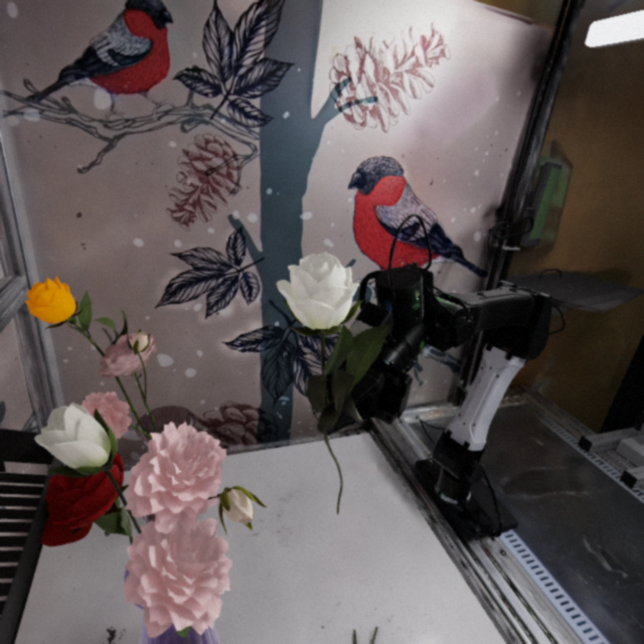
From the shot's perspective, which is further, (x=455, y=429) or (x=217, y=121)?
(x=455, y=429)

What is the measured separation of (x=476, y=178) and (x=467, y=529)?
723 mm

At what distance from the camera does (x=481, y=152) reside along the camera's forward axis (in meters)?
0.886

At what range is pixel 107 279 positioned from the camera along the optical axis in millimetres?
756

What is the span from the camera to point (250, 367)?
0.926 m

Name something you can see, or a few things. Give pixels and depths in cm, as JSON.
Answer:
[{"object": "black hanging basket", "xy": [32, 548], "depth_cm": 33.0}, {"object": "orange flower", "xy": [61, 303], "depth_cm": 56.1}, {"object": "white rose", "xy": [331, 285], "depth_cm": 30.1}]

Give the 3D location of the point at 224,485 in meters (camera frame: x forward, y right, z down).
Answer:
(0.859, -0.202, 0.340)

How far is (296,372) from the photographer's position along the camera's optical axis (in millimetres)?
975

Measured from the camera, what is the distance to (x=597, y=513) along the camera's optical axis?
0.877 metres

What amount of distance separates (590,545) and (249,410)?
751mm

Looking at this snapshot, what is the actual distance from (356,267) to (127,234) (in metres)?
0.453

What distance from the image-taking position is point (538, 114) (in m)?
0.871

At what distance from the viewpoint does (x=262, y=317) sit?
2.882 feet

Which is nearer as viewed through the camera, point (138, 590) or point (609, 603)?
point (138, 590)

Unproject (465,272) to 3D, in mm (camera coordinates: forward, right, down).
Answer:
(1017, 353, -123)

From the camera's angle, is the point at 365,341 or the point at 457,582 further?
the point at 457,582

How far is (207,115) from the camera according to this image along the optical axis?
68.4cm

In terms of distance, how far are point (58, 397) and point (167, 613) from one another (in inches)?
27.16
